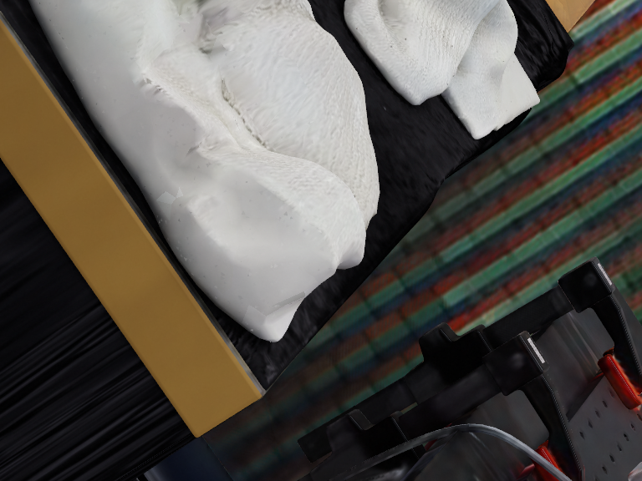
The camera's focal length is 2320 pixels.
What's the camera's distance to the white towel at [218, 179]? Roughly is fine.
0.98 meters
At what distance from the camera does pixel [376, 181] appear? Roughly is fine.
1.05 meters
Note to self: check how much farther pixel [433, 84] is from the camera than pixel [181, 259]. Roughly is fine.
0.41 meters
